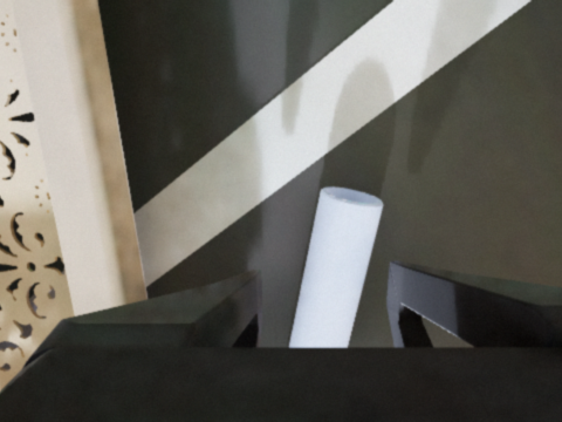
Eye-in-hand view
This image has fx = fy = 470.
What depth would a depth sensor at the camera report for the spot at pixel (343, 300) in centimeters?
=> 14 cm
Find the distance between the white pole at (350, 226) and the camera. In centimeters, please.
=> 13 cm
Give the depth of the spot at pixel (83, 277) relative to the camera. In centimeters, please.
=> 12 cm
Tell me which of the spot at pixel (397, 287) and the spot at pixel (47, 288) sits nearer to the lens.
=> The spot at pixel (397, 287)
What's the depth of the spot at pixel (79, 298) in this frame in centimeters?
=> 12 cm
